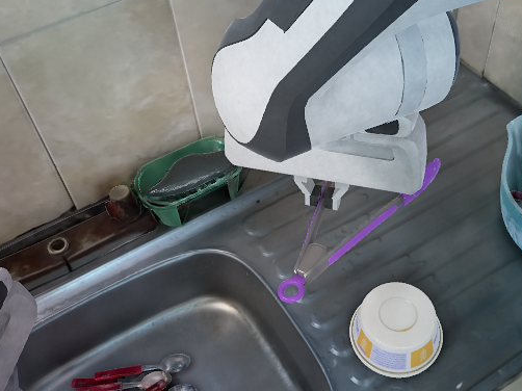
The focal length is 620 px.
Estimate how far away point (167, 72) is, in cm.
79.7
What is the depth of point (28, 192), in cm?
79.6
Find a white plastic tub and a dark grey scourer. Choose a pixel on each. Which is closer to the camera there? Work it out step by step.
White plastic tub: pixel (384, 322), depth ≈ 70.4 cm
Dark grey scourer: pixel (208, 167), depth ≈ 84.2 cm
Compare the depths: 70.4 < 84.2
Closer to the camera: white plastic tub
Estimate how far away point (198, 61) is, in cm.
81.3
